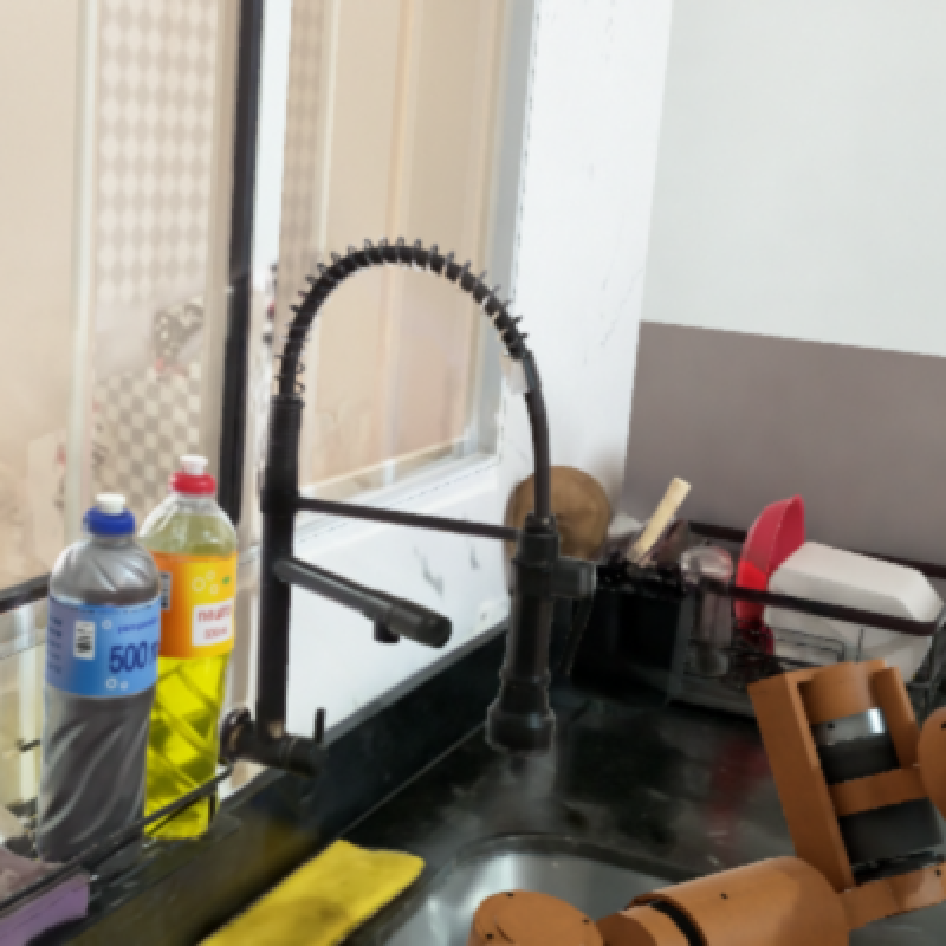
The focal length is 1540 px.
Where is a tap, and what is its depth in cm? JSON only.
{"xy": [516, 727], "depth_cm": 112.0}
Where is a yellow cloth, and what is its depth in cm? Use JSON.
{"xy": [327, 892], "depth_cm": 128.3}
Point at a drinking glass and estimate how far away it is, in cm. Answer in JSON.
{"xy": [701, 568], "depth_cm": 172.2}
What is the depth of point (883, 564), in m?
1.85
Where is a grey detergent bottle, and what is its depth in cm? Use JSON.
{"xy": [107, 580], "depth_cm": 87.3}
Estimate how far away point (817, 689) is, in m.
0.91
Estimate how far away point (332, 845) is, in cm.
137.2
